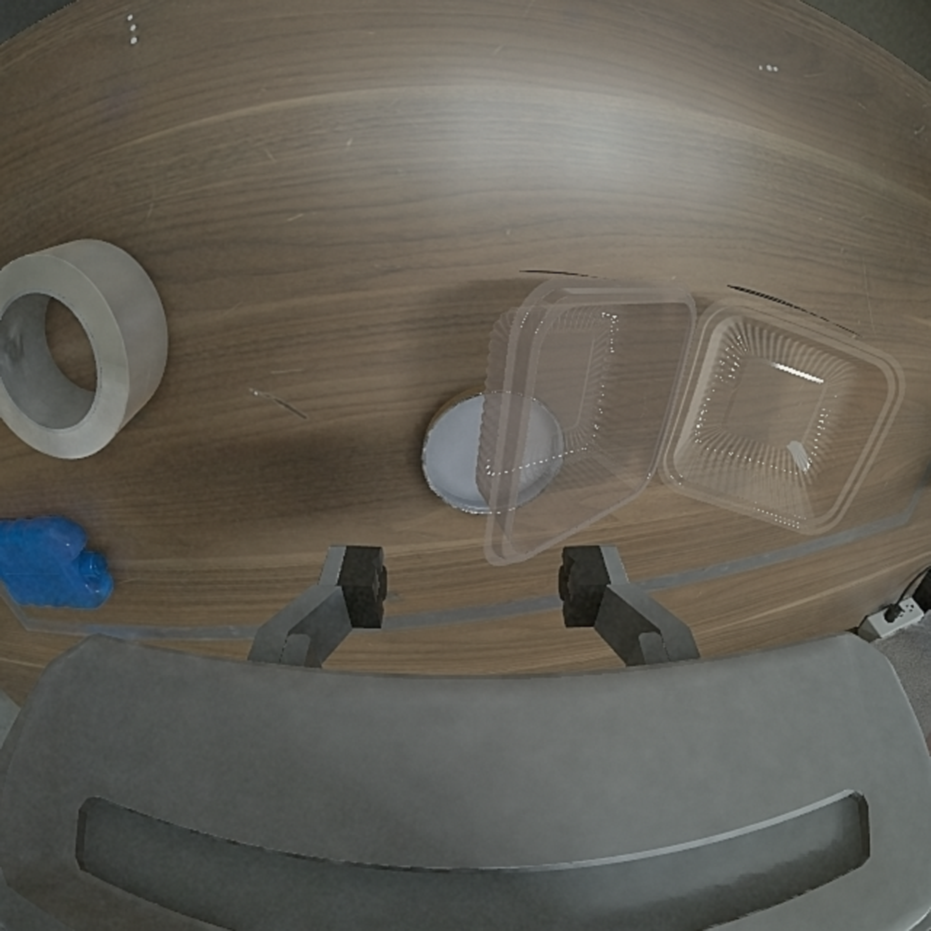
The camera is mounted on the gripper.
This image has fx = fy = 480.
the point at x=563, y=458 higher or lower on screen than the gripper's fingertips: higher
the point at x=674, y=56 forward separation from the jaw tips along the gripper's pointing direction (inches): 6.7
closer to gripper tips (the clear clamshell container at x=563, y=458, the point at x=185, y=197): clear clamshell container
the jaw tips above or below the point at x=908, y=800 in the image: above
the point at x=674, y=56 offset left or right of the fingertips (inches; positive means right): 4.4
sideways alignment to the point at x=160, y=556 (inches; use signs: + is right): -9.3
